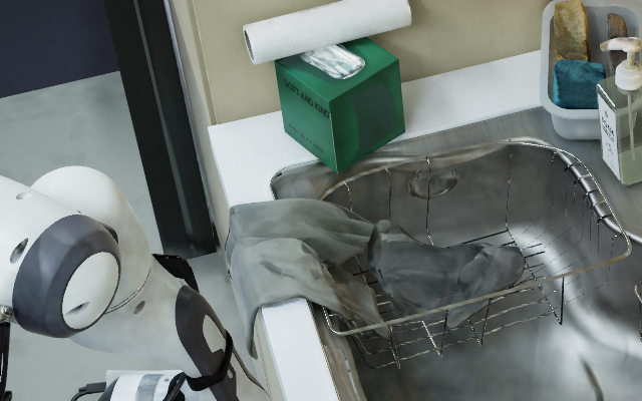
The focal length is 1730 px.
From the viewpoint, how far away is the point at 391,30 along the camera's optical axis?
2338 millimetres

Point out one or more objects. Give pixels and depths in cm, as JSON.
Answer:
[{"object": "silver wire sink rack", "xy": [380, 325], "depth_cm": 206.3}, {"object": "white paper towel roll", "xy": [299, 34], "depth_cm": 222.6}, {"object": "green tissue box", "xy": [337, 110], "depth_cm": 220.4}]

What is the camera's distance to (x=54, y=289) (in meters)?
1.375

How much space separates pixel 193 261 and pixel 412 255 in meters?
1.261

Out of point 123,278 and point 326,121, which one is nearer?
point 123,278

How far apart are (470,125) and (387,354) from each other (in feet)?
1.063

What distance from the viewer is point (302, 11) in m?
2.246

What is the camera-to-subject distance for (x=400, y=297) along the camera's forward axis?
2210 mm

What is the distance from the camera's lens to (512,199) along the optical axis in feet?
7.774

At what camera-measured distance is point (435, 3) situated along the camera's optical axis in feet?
7.632

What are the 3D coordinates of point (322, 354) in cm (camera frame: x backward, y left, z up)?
(-202.2, -0.2, -18.0)

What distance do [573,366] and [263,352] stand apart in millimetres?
571

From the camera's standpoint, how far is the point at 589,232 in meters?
2.267

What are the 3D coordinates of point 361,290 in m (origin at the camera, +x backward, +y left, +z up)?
(-2.200, -0.052, -0.114)

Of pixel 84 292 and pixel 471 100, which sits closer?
pixel 84 292

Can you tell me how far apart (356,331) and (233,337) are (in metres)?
1.231

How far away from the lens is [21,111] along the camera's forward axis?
3881 mm

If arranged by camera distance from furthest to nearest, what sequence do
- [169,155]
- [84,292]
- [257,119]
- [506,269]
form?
[169,155]
[257,119]
[506,269]
[84,292]
